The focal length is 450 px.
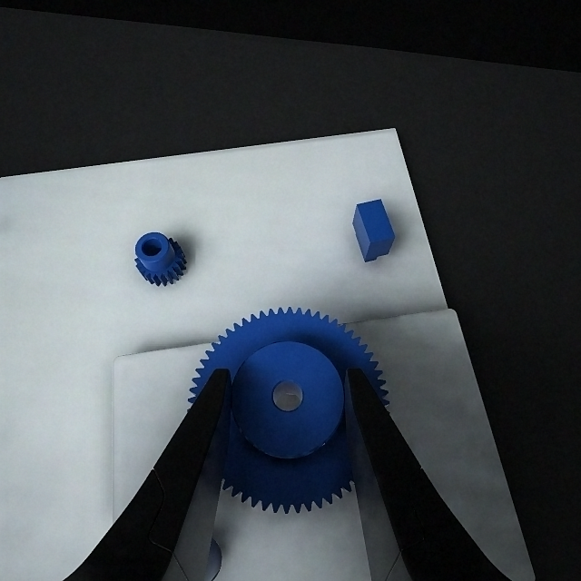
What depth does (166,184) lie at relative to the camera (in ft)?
0.791

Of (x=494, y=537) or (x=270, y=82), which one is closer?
(x=494, y=537)

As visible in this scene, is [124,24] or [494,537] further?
[124,24]

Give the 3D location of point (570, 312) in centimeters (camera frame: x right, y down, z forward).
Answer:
(13.5, 1.1, 21.8)

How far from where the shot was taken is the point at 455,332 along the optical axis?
19.5 cm

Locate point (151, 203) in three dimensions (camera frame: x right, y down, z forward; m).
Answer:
(-0.073, -0.045, 0.237)

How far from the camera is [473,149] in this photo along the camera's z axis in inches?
10.03

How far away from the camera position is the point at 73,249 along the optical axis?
0.227 m

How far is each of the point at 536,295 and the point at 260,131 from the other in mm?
172

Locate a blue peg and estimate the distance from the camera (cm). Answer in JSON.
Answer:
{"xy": [369, 239], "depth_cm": 19.9}

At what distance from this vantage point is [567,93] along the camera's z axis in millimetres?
269

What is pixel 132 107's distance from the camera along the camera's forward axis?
0.269 m

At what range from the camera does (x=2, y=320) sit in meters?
0.214

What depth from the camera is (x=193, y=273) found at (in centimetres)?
22.2

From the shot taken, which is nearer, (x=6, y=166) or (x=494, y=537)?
(x=494, y=537)

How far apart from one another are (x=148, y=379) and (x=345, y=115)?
18.3 centimetres

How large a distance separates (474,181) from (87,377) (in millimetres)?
220

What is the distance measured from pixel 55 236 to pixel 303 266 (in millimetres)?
127
